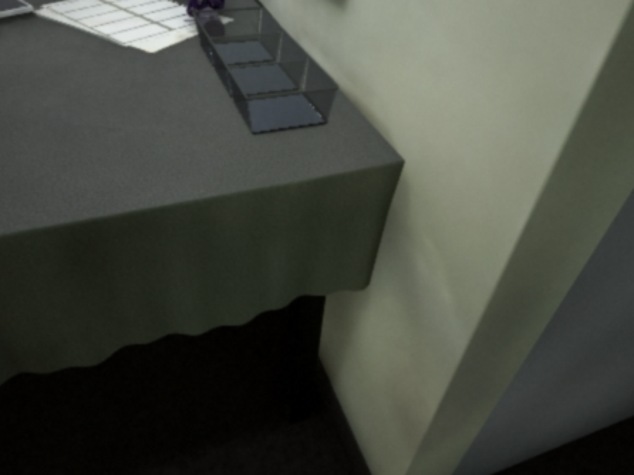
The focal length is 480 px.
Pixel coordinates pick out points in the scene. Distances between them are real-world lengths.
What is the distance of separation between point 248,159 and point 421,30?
238 mm

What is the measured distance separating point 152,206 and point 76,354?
24.7 cm

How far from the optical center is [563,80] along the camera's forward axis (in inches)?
13.99

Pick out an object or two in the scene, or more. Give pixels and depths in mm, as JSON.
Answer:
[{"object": "clear divided tray", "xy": [289, 90], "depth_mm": 684}, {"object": "white label sheets", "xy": [131, 26], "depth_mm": 848}]

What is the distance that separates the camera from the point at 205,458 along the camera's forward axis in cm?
100.7

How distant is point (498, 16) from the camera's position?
0.401m

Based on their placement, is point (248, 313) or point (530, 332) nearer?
point (530, 332)

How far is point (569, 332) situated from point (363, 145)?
0.377 meters

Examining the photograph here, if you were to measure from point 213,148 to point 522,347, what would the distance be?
45.3 centimetres

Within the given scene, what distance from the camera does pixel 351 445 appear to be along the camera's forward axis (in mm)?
985

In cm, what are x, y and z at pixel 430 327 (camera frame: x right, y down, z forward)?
(14.2, 11.3, 61.0)

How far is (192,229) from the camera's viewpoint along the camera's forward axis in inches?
20.77

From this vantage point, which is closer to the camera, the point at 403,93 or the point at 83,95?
the point at 403,93

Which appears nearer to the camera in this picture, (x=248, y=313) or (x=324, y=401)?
(x=248, y=313)

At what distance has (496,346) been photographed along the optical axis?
0.572 metres

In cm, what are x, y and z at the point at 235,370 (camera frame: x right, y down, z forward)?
(-20.0, 32.2, 116.5)

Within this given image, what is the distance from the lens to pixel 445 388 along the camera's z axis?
605 mm

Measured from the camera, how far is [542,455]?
3.524 ft
